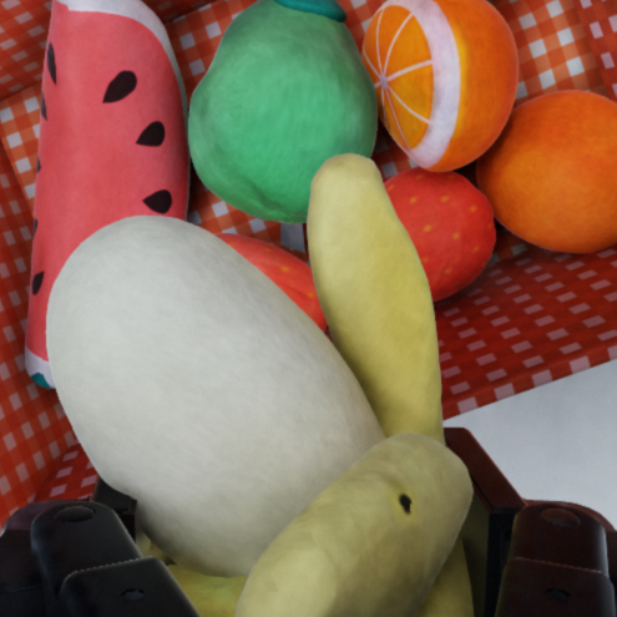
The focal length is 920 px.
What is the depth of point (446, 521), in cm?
11.4
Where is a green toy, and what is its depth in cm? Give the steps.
Pixel: (249, 106)
Edge pixels: (220, 199), (346, 27)
Span in the image = sqrt((346 - 220)**2 + (199 - 27)**2) = 213 px
Actual span ~ 7.1 cm
Distance = focal length * actual span / span in the image = 920 * 7.1 / 213 = 30.7 cm
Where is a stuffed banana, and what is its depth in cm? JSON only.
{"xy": [237, 497], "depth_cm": 13.1}
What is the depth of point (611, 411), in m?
0.346
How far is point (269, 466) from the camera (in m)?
0.130
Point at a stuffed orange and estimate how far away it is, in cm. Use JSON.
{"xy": [445, 31], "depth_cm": 26.9}
